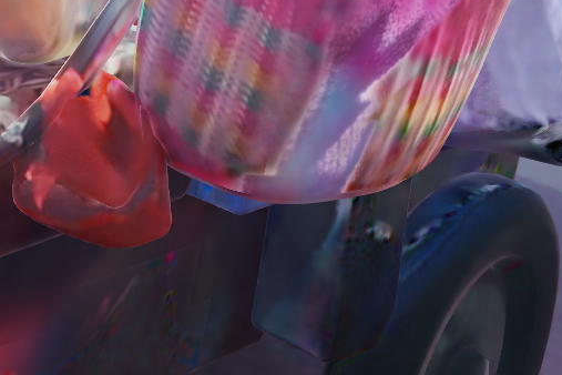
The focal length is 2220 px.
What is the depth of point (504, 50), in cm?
212.3
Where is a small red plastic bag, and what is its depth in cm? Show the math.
Pixel: (74, 193)
Edges: (49, 126), (168, 231)
Size in the image = sqrt((168 - 49)**2 + (231 - 126)**2) = 159 px
Physical size ~ 13.1 cm
Depth = focal length * physical size / size in the image = 2220 * 13.1 / 159 = 182.9 cm
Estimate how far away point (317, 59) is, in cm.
174.4
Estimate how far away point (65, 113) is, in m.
1.784
